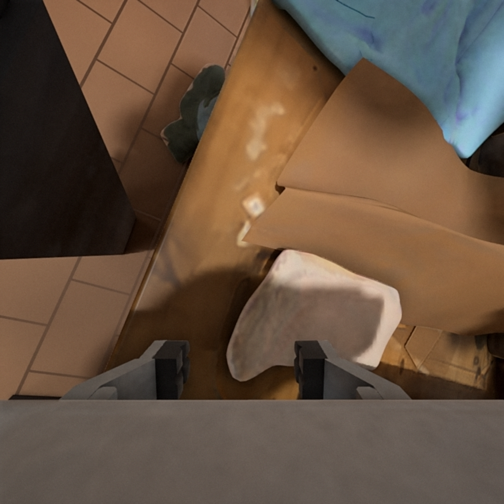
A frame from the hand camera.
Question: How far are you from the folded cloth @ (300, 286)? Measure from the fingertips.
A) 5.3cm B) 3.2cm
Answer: A

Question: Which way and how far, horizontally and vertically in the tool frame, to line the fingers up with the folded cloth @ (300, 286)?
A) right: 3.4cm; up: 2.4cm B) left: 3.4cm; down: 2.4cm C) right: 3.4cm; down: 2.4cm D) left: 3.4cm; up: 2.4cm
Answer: A

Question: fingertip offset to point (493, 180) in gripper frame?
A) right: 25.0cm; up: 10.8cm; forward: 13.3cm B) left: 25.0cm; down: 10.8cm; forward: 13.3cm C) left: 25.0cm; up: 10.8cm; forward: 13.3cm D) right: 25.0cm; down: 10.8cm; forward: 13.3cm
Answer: A

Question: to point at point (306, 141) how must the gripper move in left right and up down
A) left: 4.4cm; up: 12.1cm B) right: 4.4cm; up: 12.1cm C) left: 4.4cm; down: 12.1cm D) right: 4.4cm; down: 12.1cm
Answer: B

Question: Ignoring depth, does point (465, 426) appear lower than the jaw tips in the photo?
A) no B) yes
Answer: B

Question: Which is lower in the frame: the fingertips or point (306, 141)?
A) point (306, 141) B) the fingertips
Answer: B

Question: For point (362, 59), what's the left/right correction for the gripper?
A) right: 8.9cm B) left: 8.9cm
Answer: A

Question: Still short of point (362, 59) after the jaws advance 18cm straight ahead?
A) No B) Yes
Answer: A

